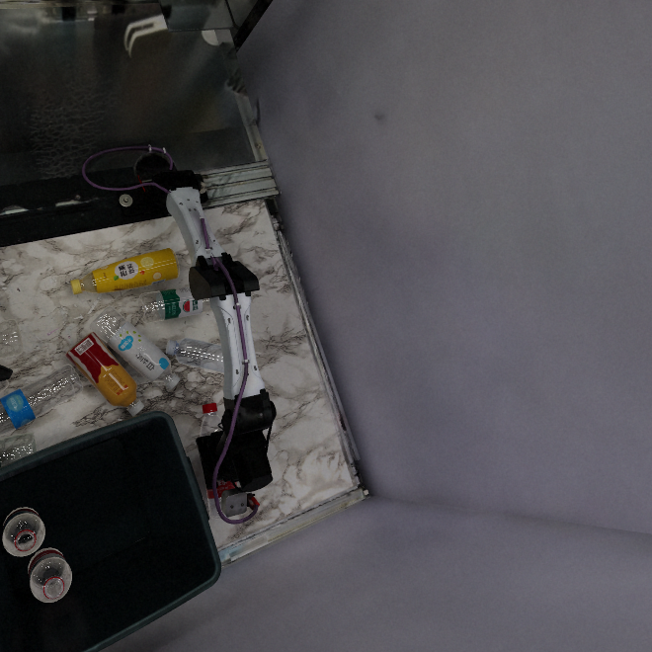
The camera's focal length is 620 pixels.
I'd like the distance from the camera to the yellow plastic bottle at (144, 269). Report lengths in inches.
49in
Check which of the spot at (598, 322) and the clear plastic bottle at (25, 398) is farther from the camera.
the clear plastic bottle at (25, 398)
Depth of the spot at (186, 544) from the viewer? Report lengths in inches.
42in
So how far away from us is the spot at (70, 306) in this picture? Report lengths in inches.
49in
